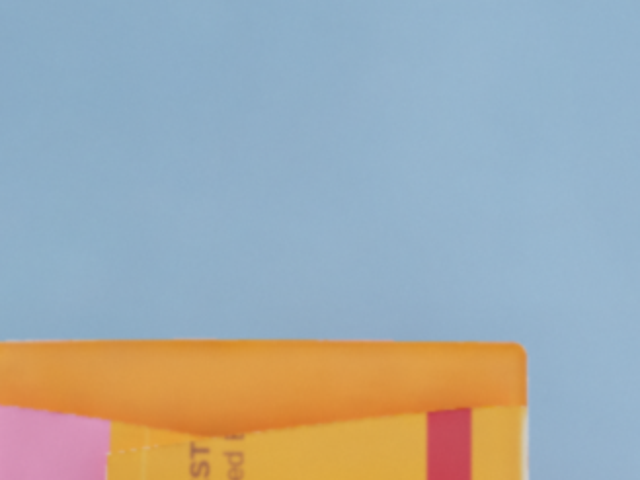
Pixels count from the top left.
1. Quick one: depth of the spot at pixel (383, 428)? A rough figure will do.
The spot at pixel (383, 428) sits about 13 cm away.
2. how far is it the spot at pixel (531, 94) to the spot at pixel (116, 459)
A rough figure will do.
I'd say 14 cm.
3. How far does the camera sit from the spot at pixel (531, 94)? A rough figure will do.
Around 25 cm.
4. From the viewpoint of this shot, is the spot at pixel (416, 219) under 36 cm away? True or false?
true
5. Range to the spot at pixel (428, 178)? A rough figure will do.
Roughly 25 cm.
